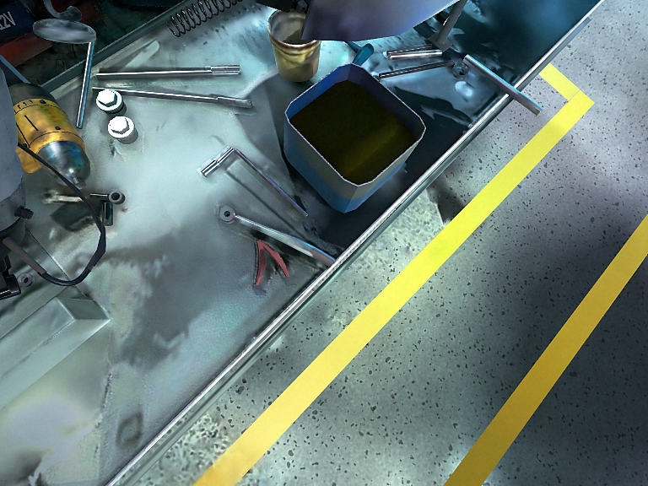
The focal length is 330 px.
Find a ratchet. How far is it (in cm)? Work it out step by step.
Position in the image: (321, 254)
Edges: (220, 211), (333, 263)
Size in the image = √((333 - 220)² + (263 - 211)²) = 124 px
True size ≈ 19.8 cm
Depth = focal length · true size / size in the image = 330 · 19.8 / 124 = 52.7 cm
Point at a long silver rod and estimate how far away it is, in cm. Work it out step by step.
Position in the image: (225, 70)
Edges: (96, 75), (240, 70)
Size in the image = √((240 - 96)² + (75 - 70)²) = 144 px
True size ≈ 24.1 cm
Depth = focal length · true size / size in the image = 330 · 24.1 / 144 = 55.2 cm
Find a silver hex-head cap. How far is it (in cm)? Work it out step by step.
Position in the image: (121, 124)
Edges: (115, 138), (132, 121)
Size in the image = √((132 - 115)² + (138 - 121)²) = 24 px
True size ≈ 3.9 cm
Depth = focal length · true size / size in the image = 330 · 3.9 / 24 = 53.6 cm
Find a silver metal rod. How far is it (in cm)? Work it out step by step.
Position in the image: (236, 100)
Edges: (92, 87), (252, 103)
Size in the image = √((252 - 92)² + (103 - 87)²) = 161 px
True size ≈ 26.6 cm
Depth = focal length · true size / size in the image = 330 · 26.6 / 161 = 54.5 cm
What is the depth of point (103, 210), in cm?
51.4
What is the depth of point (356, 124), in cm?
51.6
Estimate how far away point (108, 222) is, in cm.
51.1
